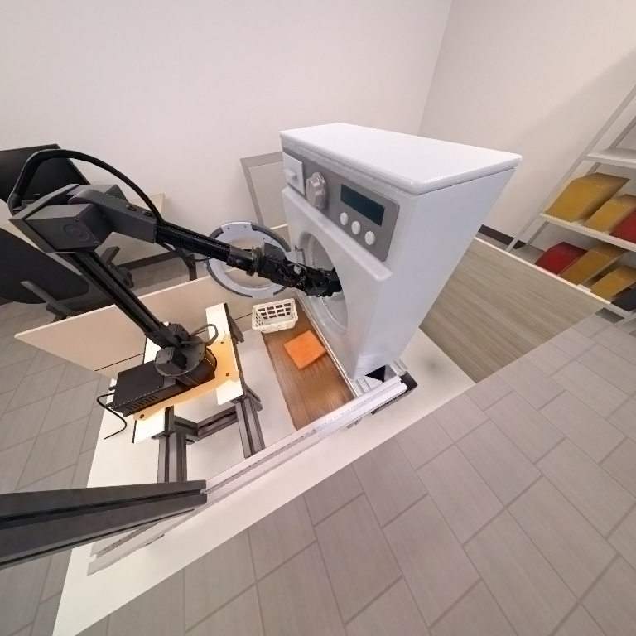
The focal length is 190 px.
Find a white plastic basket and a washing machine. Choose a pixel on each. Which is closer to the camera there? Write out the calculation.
White plastic basket: at (270, 323), depth ≈ 68.4 cm
Washing machine: at (398, 218), depth ≈ 19.3 cm
Compare the depths: 19.3 < 68.4
Closer to the camera: washing machine
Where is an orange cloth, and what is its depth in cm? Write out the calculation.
Position in the image: (303, 354)
Opposite edges: (291, 357), (317, 339)
Span in the image = √((317 − 291)² + (357 − 339)²) = 32 px
Actual span ≈ 10.2 cm
Distance = focal length × actual span ÷ span in the image = 190 × 10.2 ÷ 32 = 60.6 cm
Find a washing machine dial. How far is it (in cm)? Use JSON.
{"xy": [312, 183], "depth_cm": 28.8}
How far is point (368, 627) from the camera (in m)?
0.78
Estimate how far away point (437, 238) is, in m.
0.22
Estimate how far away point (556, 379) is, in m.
1.34
